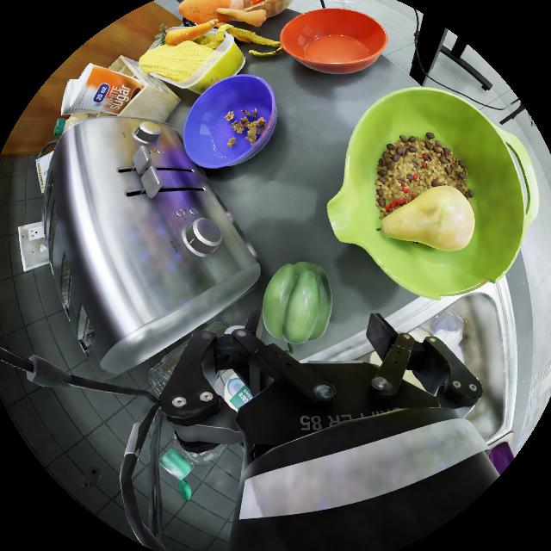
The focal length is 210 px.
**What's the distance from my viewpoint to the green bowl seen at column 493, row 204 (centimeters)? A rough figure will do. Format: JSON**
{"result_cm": 12}

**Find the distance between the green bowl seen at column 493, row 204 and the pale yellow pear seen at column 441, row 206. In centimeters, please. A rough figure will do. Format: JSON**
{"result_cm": 9}

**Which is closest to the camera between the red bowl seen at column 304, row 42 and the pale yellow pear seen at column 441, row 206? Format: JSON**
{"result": "pale yellow pear"}

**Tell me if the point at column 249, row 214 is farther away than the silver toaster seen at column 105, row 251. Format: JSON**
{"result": true}

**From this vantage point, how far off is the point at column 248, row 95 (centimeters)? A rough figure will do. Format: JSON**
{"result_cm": 22}

